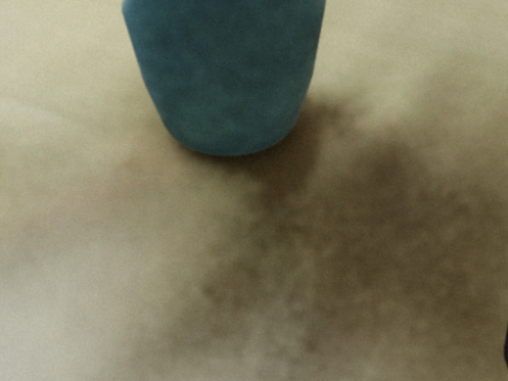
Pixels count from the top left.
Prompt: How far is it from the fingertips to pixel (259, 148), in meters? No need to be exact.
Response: roughly 0.15 m

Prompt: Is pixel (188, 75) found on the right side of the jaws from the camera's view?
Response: no

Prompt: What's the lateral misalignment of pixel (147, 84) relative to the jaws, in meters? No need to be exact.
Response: left 0.04 m

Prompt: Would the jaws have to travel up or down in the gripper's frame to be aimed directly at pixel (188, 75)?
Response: up

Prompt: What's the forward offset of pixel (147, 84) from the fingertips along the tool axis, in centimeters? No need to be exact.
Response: roughly 15 cm

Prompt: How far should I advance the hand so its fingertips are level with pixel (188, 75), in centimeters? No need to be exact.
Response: roughly 13 cm

